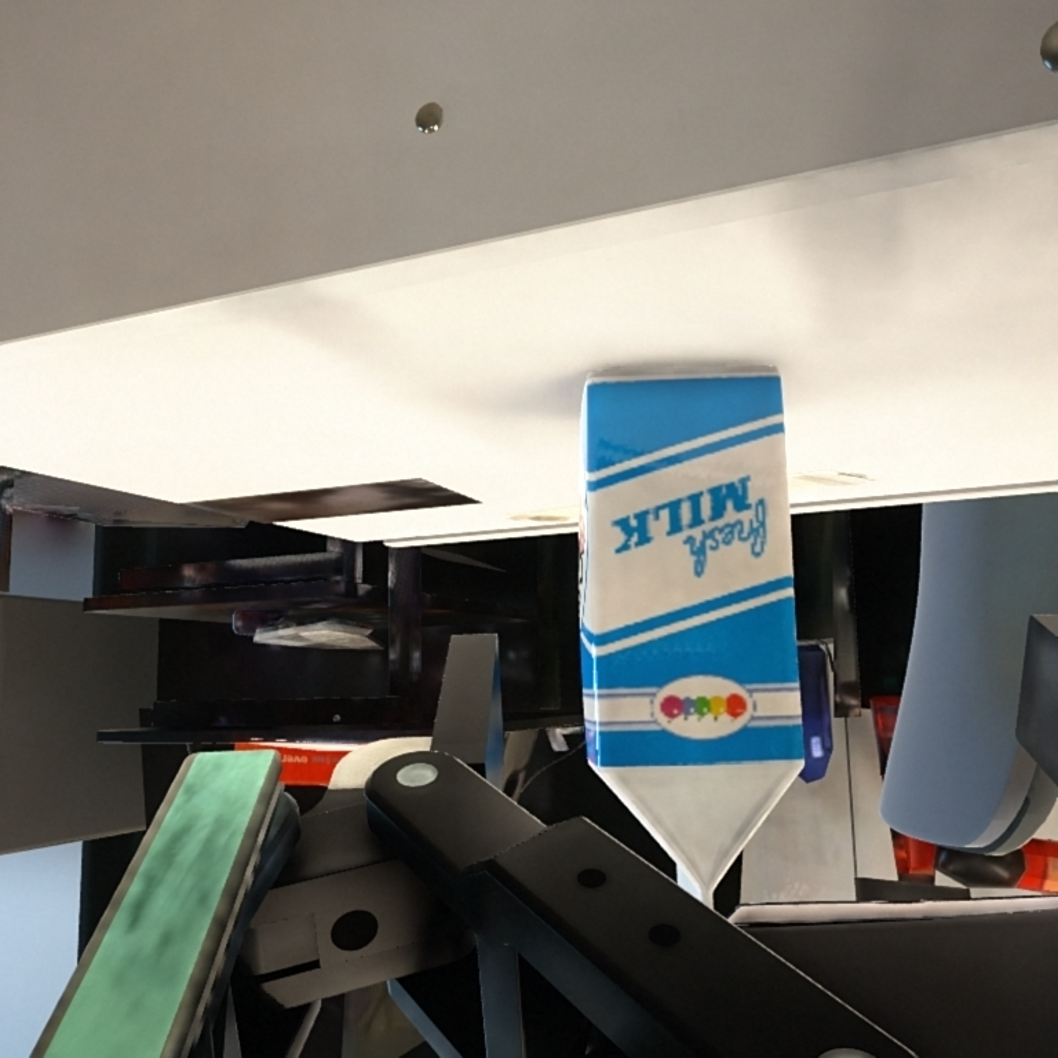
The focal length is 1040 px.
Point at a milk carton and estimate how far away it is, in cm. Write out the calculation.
Location: (686, 467)
Edges: (580, 643), (796, 631)
Span in pixels = sqrt((796 - 580)^2 + (643 - 631)^2) = 216 px
Real span ≈ 4.1 cm
Distance = focal length * real span / span in pixels = 1040 * 4.1 / 216 = 19.7 cm
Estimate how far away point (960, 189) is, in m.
0.13
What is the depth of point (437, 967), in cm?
11.9
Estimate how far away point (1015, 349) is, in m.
0.20
